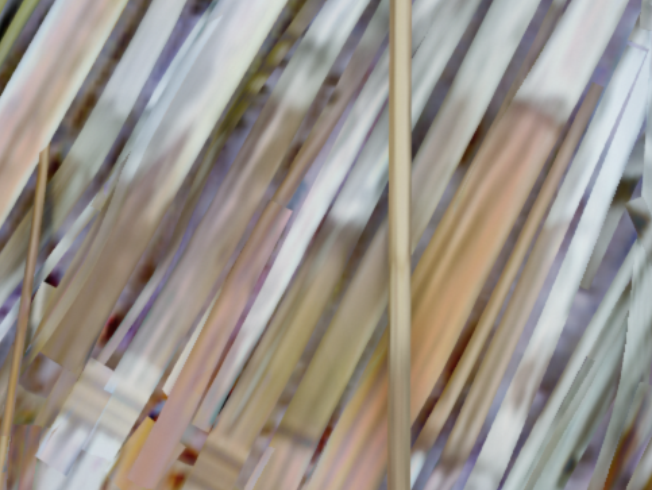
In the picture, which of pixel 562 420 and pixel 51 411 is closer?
pixel 562 420

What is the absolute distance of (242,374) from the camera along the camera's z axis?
0.783ft

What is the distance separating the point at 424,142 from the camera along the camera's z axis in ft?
0.766

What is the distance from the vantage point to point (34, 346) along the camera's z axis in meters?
0.247

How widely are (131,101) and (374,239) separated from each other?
0.110 m

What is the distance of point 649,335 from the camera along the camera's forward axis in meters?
0.212

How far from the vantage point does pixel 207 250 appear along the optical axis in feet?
0.807

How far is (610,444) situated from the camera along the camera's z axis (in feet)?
0.685

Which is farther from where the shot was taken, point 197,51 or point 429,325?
point 197,51

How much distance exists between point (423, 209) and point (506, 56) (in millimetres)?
64

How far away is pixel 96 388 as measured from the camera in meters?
0.246

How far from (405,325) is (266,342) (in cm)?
5.2

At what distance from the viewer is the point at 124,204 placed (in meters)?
0.249

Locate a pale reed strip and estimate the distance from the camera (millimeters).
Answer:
(398,293), 226 millimeters

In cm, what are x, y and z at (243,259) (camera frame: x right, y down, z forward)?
(-2.9, 0.6, 23.9)

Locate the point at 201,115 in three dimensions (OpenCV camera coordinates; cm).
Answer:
(-4.5, -4.8, 24.9)

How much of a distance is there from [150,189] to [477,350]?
133 mm
